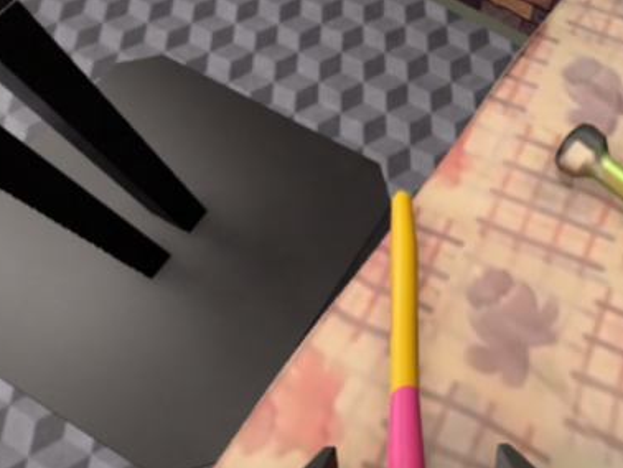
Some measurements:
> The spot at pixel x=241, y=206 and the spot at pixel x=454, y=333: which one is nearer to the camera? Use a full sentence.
Checking the spot at pixel x=241, y=206 against the spot at pixel x=454, y=333, the one with less depth is the spot at pixel x=454, y=333.
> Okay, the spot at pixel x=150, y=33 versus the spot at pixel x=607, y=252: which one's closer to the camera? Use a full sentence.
From the camera's viewpoint, the closer of the spot at pixel x=150, y=33 and the spot at pixel x=607, y=252 is the spot at pixel x=607, y=252.
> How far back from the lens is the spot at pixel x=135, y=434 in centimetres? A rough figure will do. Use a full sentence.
From the lens, the spot at pixel x=135, y=434 is about 63cm away.
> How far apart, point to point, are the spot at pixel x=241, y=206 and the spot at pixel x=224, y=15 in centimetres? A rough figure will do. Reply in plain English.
Straight-line distance, the spot at pixel x=241, y=206 to the spot at pixel x=224, y=15: 84cm.
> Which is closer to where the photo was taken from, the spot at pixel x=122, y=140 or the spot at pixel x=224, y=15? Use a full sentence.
Weighing the spot at pixel x=122, y=140 against the spot at pixel x=224, y=15 for camera distance, the nearer is the spot at pixel x=122, y=140.
